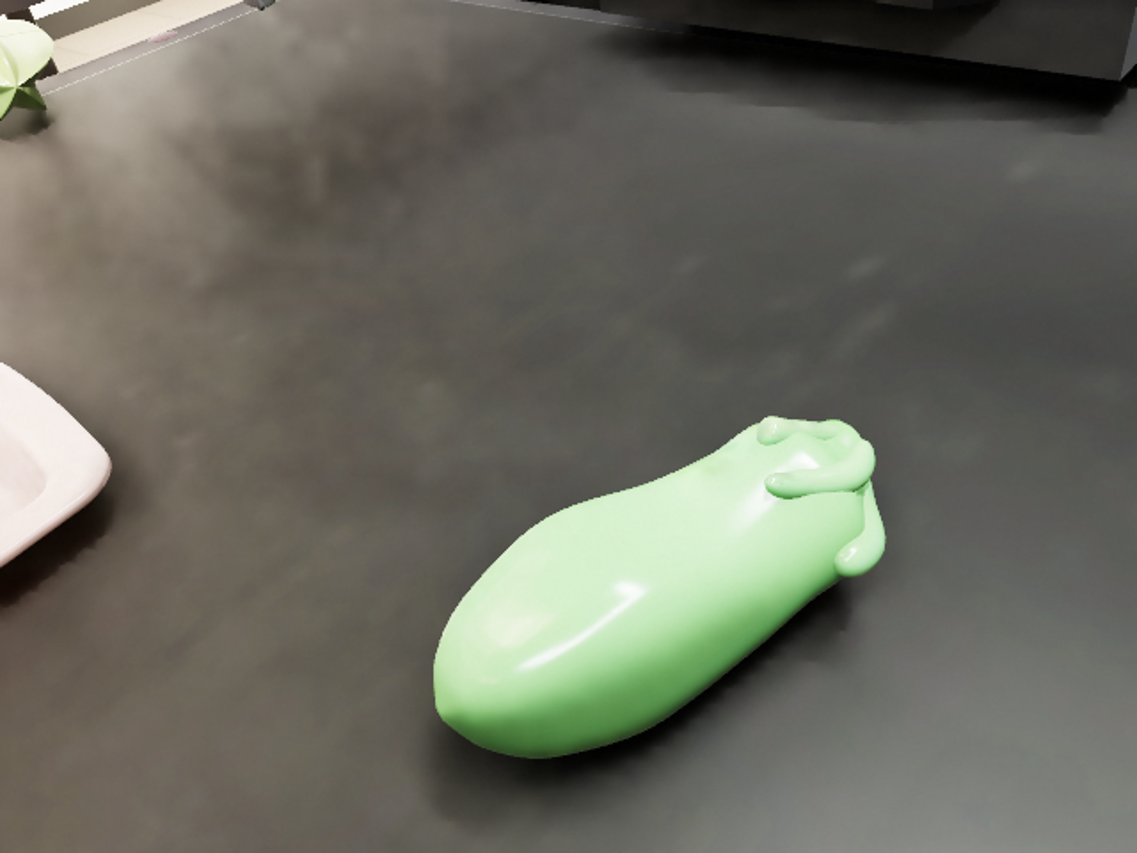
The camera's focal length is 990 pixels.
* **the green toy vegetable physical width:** 3 centimetres
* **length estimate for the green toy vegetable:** 7 centimetres
